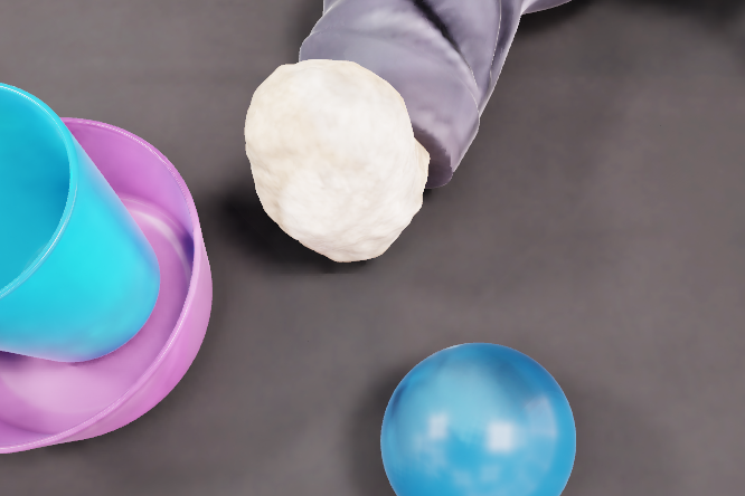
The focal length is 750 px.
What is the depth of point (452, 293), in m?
0.290
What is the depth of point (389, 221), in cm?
25.3
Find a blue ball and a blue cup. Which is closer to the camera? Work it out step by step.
Blue ball: pixel (488, 421), depth ≈ 21.4 cm
Blue cup: pixel (25, 244), depth ≈ 28.3 cm
Compare the depths: 21.4 < 28.3
Closer: blue ball
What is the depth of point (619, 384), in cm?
27.7
